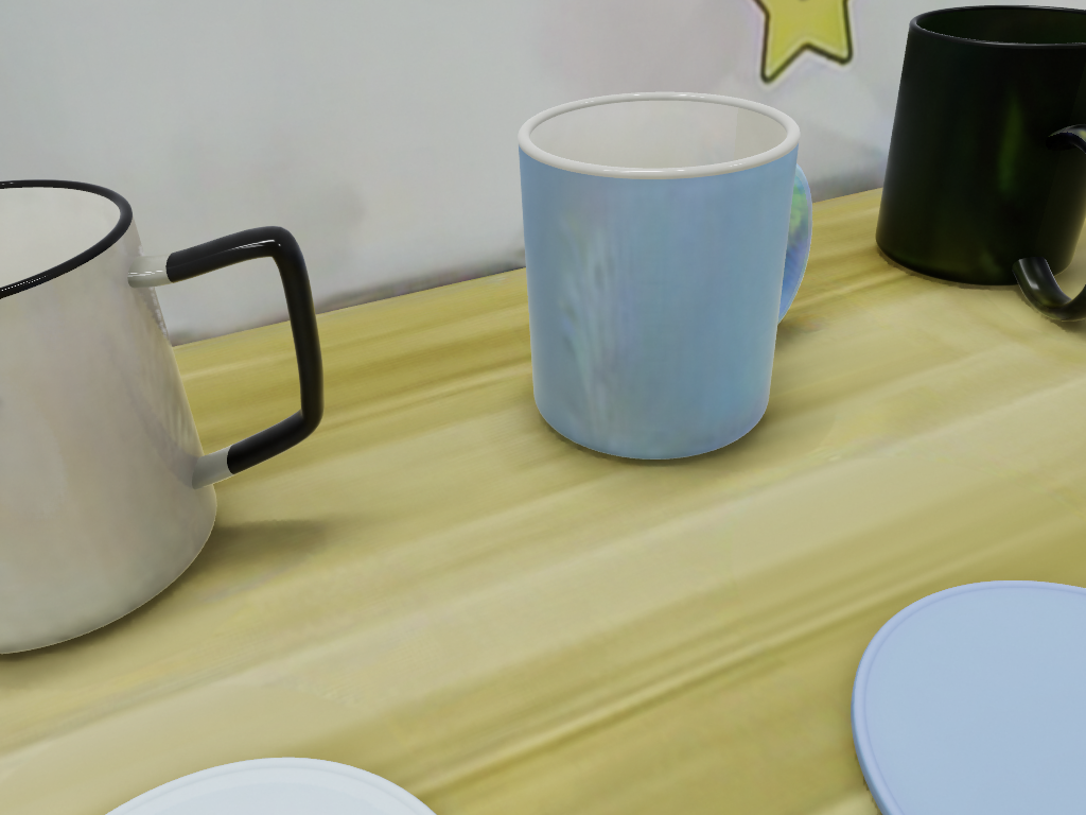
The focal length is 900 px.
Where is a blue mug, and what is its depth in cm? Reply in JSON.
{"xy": [707, 203], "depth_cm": 23.2}
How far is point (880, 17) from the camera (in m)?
0.453
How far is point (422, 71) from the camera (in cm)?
35.7
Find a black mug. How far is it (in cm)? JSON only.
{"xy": [1004, 208], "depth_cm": 34.8}
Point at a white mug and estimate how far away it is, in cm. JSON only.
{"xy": [127, 483], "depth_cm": 21.7}
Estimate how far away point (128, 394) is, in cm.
21.2
